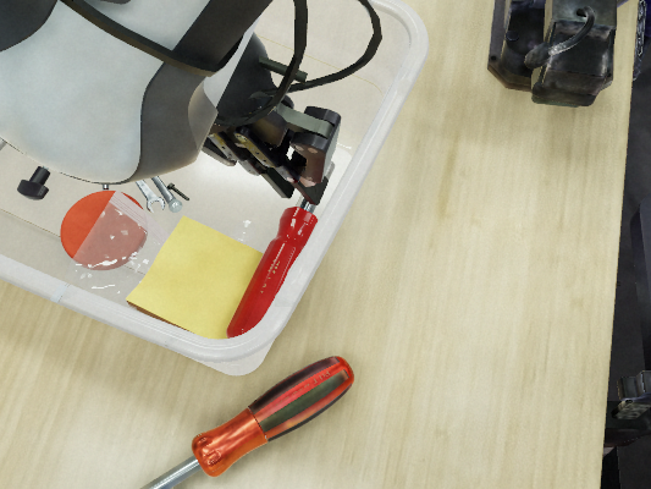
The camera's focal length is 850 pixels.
**Question:** The flat red lid at (98, 201) is how far from the camera, in m? Return JSON.
**Answer:** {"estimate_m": 0.630}

**Question:** The spot at pixel (464, 481) is how far from the camera, in m? Return JSON.
**Answer:** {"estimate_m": 0.548}

**Question:** The red screwdriver at (213, 456) is how far from the camera, in m? Return JSON.
**Answer:** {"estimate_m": 0.530}

**Question:** The spot at pixel (80, 67) is how far from the camera, in m? Return JSON.
**Answer:** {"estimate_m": 0.259}

**Question:** The spot at pixel (160, 312) is how far from the camera, in m? Return JSON.
**Answer:** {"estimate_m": 0.588}

**Question:** The spot at pixel (136, 159) is how far from the camera, in m? Return JSON.
**Answer:** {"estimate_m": 0.300}

**Question:** Along the viewing direction, how far away is the spot at pixel (148, 199), in m? Return JSON.
**Answer:** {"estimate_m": 0.639}

